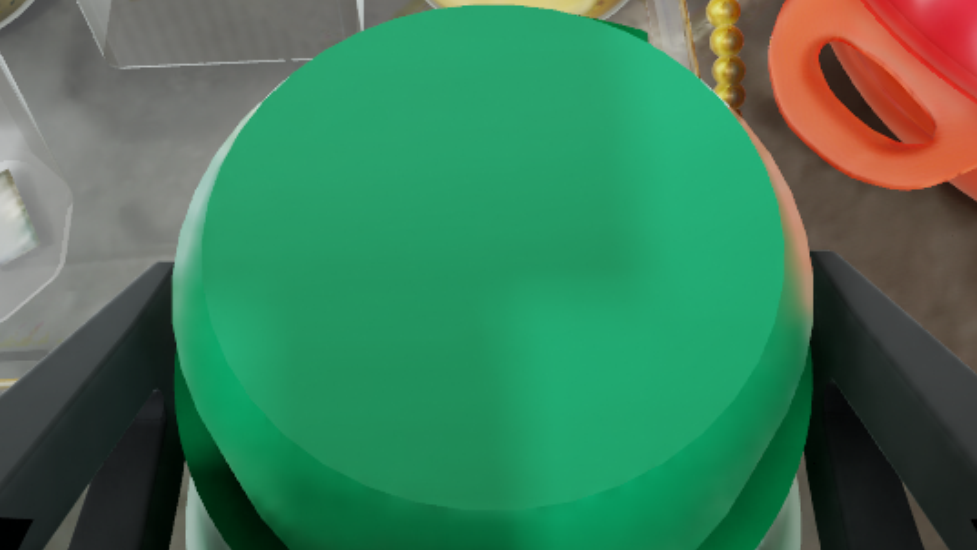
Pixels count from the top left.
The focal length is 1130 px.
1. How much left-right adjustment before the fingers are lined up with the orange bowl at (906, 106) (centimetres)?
12.3 cm to the right
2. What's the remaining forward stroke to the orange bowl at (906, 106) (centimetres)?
18.1 cm
